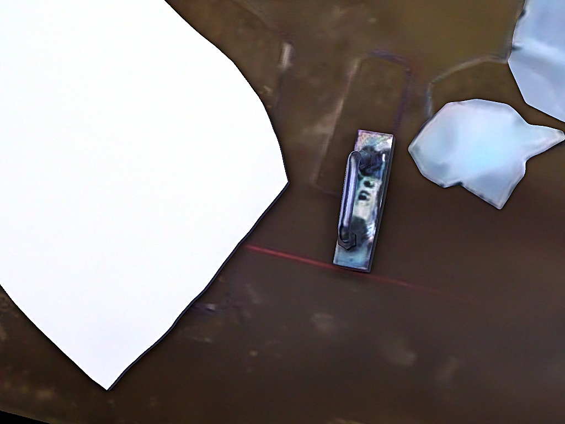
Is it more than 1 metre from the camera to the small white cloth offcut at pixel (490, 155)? yes
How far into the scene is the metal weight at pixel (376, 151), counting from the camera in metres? roughly 1.82 metres
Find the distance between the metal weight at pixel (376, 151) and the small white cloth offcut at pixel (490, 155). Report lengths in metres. roughly 0.16 metres
